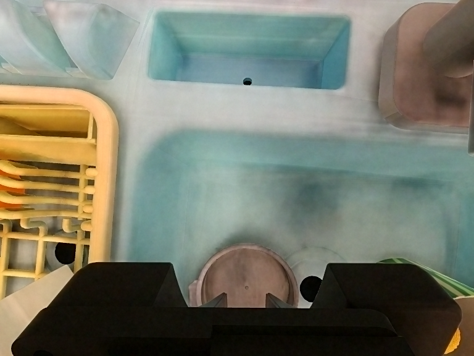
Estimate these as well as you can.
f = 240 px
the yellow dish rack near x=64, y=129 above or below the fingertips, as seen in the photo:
Above
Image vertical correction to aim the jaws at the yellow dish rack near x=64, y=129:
Up
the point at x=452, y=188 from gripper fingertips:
15.4 centimetres
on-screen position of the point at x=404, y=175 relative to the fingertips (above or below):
Above
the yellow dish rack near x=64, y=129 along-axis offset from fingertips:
3.8 centimetres
